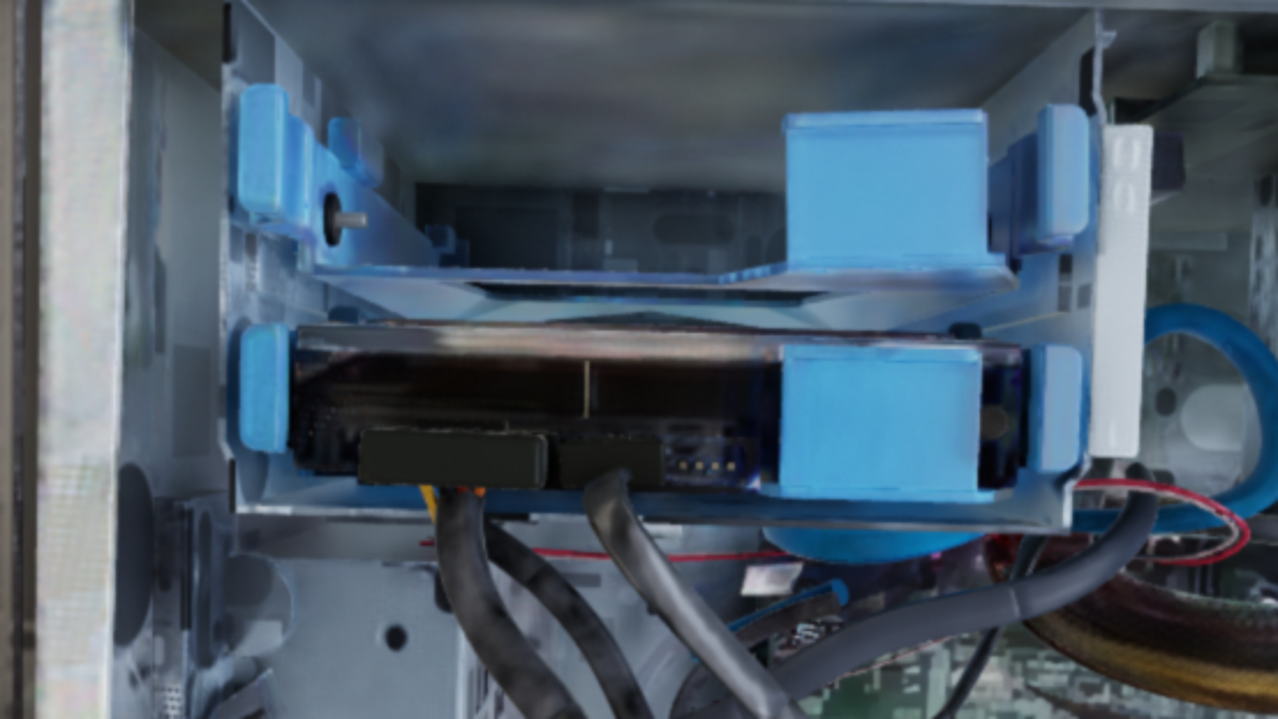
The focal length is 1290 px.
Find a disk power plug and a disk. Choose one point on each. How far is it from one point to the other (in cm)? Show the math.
Disk power plug: pixel (400, 449), depth ≈ 16.3 cm
Disk: pixel (532, 377), depth ≈ 17.8 cm
Difference across the image ≈ 1.9 cm
Depth difference = 17.8 - 16.3 = 1.5 cm
Distance = √(difference across the image² + depth difference²) = √(1.9² + 1.5²) = 2.4 cm
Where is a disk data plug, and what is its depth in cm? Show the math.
Pixel: (576, 463)
Edges: (559, 464), (665, 464)
Span in pixels = 665 - 559 = 106 px
Actual span ≈ 1.4 cm
Depth = focal length · actual span / span in pixels = 1290 · 1.4 / 106 = 17.0 cm
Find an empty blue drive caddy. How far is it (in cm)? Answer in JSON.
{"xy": [953, 227], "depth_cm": 16.9}
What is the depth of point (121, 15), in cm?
15.5
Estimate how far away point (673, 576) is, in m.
0.160
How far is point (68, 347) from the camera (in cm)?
15.6
